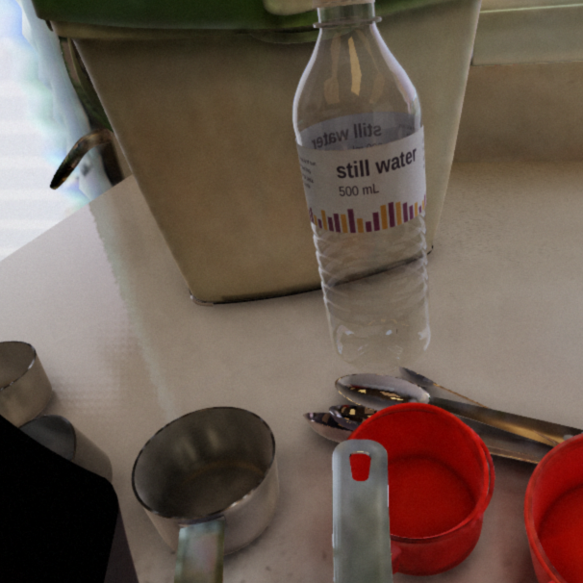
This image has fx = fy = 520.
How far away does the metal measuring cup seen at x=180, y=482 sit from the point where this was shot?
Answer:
25.9 cm.
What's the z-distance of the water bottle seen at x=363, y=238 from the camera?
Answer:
25.8 cm.
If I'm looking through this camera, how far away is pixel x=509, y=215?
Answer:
47.3 cm.
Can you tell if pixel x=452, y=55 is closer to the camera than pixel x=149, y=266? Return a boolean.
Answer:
True
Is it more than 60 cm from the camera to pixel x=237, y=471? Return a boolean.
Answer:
False
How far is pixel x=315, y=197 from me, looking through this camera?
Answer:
26.1 cm.
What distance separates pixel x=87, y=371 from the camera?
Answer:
35.3 cm.
